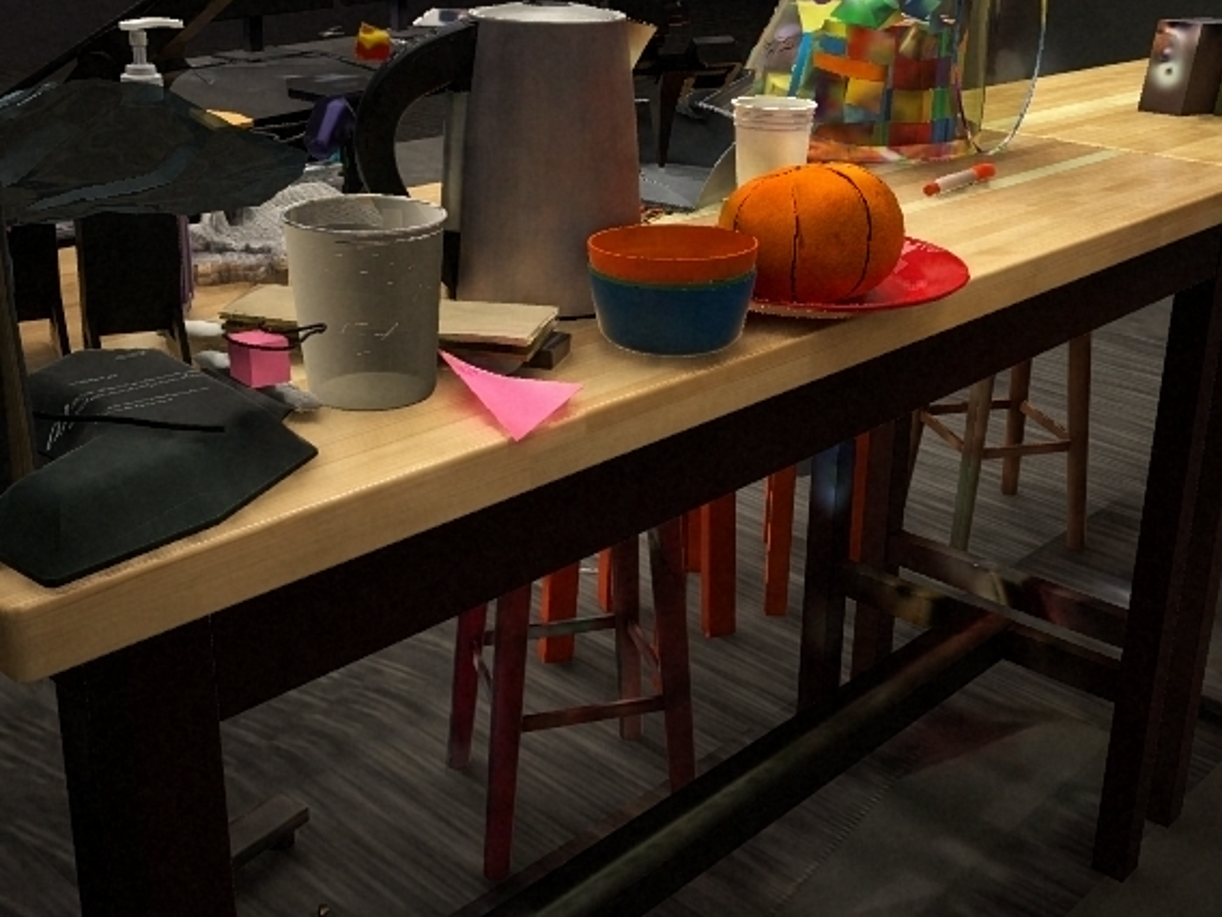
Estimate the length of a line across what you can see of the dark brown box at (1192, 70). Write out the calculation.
Physical size ≈ 13.9 cm
Edge pixels: (1182, 115), (1206, 17)
Apparent size = √((1206 − 1182)² + (115 − 17)²) = 101 px
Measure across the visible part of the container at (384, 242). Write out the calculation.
Physical size ≈ 8.8 cm
Edge pixels: (295, 302), (441, 302)
Apparent size = 441 − 295 = 146 px
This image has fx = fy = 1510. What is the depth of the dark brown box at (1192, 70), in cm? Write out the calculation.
Distance = focal length × physical size ÷ apparent size = 1510 × 13.9 ÷ 101 = 207.8 cm
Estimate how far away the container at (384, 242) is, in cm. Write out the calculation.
Distance = focal length × physical size ÷ apparent size = 1510 × 8.8 ÷ 146 = 91.0 cm
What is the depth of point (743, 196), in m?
1.156
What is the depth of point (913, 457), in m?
3.126
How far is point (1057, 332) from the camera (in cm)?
147.8
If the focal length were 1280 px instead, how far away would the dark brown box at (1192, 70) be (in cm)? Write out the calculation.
Distance = focal length × physical size ÷ apparent size = 1280 × 13.9 ÷ 101 = 176.2 cm
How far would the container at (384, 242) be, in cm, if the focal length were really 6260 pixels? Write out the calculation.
Distance = focal length × physical size ÷ apparent size = 6260 × 8.8 ÷ 146 = 377.3 cm
